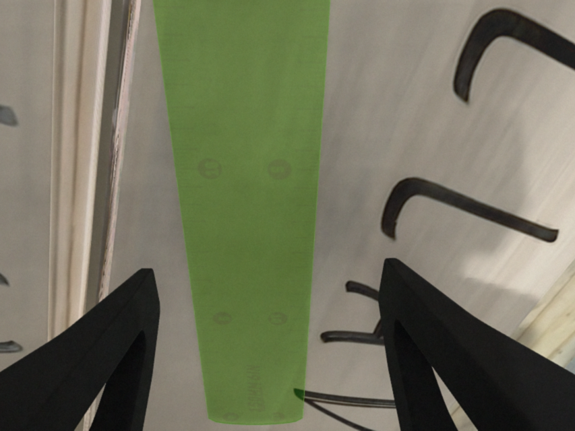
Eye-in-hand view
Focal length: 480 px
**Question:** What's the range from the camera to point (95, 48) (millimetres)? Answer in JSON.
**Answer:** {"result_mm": 102}

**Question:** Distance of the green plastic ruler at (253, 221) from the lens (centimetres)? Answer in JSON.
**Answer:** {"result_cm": 11.9}

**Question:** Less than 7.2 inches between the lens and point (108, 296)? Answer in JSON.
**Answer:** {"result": true}

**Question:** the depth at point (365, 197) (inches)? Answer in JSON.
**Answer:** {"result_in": 4.6}

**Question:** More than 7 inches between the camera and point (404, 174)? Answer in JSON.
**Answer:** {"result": false}

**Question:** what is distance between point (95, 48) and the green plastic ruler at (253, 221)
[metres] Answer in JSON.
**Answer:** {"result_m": 0.053}

